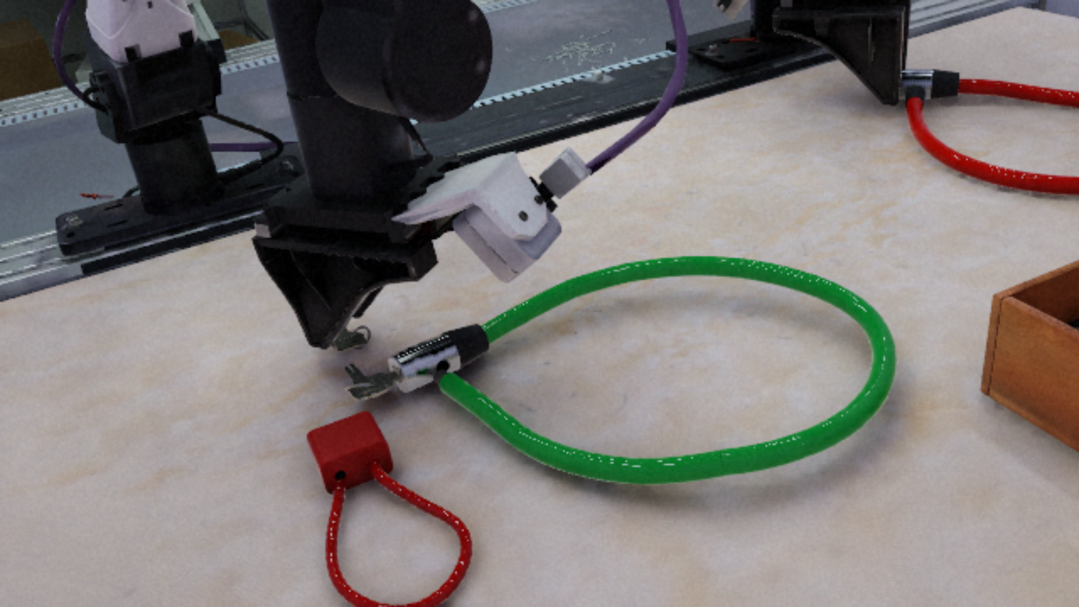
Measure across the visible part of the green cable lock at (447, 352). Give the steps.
True size ≈ 5.5 cm
Edges: (398, 374), (486, 335)
Apparent size = √((486 − 398)² + (374 − 335)²) = 96 px
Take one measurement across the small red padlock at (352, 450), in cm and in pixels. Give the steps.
True size ≈ 3.5 cm
Edges: (315, 464), (385, 439)
Apparent size = √((385 − 315)² + (464 − 439)²) = 74 px
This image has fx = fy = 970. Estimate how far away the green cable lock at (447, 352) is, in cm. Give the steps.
Depth = focal length × true size ÷ apparent size = 970 × 5.5 ÷ 96 = 55.6 cm
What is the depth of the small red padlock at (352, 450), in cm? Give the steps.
Depth = focal length × true size ÷ apparent size = 970 × 3.5 ÷ 74 = 45.9 cm
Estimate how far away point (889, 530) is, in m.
0.409
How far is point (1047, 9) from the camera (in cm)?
107.7
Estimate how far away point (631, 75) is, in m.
0.982
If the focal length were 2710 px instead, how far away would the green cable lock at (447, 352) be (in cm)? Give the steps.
Depth = focal length × true size ÷ apparent size = 2710 × 5.5 ÷ 96 = 155.3 cm
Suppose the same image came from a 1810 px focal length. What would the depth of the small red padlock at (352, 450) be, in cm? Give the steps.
Depth = focal length × true size ÷ apparent size = 1810 × 3.5 ÷ 74 = 85.6 cm
